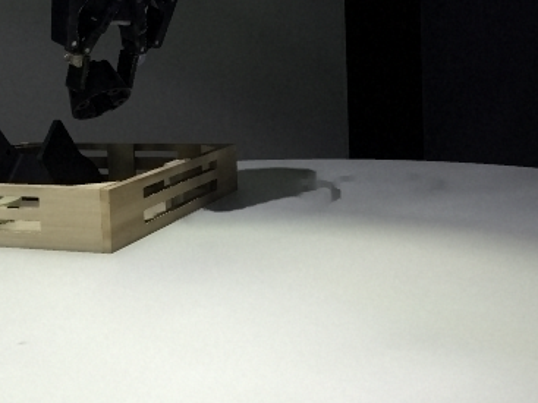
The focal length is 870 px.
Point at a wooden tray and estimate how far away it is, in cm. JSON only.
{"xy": [172, 191], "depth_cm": 78.8}
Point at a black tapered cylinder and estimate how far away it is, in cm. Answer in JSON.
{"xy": [87, 104], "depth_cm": 84.3}
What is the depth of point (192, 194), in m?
0.929
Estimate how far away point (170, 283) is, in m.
0.586
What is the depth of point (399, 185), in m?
0.934
